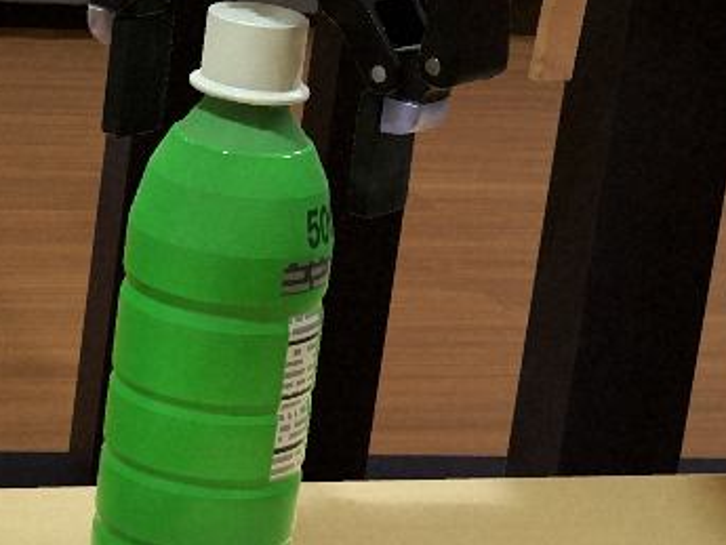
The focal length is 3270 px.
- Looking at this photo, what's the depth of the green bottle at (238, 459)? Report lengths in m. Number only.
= 0.97
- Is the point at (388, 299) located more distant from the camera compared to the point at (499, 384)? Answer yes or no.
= no
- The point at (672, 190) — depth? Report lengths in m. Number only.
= 1.44
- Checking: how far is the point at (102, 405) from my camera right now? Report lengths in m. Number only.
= 2.15
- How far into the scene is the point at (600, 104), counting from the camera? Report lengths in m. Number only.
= 1.44
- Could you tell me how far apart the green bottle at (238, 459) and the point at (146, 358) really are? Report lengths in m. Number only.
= 0.04
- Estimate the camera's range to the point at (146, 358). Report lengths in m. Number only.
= 0.97
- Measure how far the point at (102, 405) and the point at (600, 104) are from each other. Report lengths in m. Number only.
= 0.78
